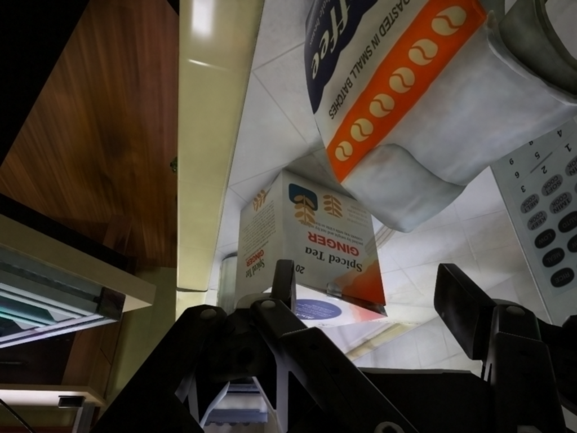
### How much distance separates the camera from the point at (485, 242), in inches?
Roughly 21.0 in.

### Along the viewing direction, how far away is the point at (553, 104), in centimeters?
It's 10.9 cm away.

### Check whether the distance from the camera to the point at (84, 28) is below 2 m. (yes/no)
Yes.

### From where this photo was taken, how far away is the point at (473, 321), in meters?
The camera is 0.125 m from the point at (473, 321).

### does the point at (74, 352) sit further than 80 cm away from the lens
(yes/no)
Yes.

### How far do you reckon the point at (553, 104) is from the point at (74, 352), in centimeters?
~203.5 cm

